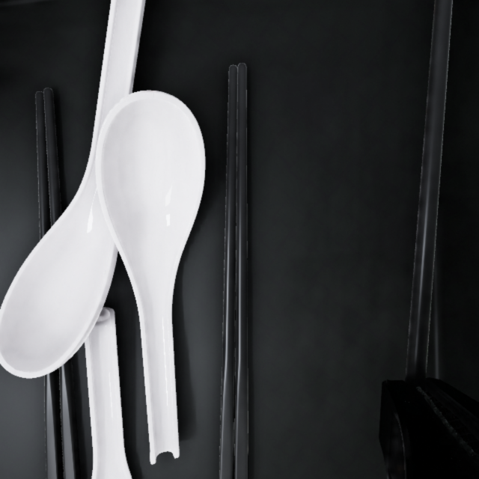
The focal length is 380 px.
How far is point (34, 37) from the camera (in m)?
0.154
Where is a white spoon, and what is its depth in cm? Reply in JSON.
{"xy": [144, 150], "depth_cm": 14.3}
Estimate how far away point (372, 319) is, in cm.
16.5
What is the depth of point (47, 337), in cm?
15.4
